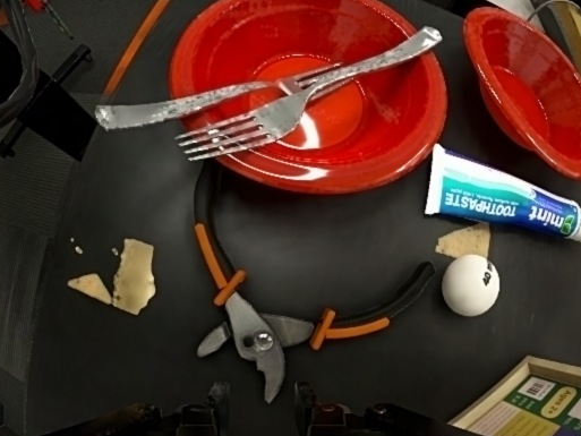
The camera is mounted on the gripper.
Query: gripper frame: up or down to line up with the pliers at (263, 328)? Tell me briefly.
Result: You'd move up.
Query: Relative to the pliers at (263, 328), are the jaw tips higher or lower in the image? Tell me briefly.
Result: The jaw tips are lower in the image.
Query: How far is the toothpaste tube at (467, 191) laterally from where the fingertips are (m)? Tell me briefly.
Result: I'd say 0.140m to the right.
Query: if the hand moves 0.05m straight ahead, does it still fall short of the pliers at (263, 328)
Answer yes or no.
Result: No.
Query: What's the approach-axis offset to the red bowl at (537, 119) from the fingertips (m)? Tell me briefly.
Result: 0.035m more.
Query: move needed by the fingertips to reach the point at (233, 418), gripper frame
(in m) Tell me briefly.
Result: 0.019m to the left, 0.031m down and 0.041m forward.
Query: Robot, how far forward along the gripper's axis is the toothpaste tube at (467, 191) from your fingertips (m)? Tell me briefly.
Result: Around 0.020m to go.
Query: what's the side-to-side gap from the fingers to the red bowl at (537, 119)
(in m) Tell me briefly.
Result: Around 0.272m to the right.
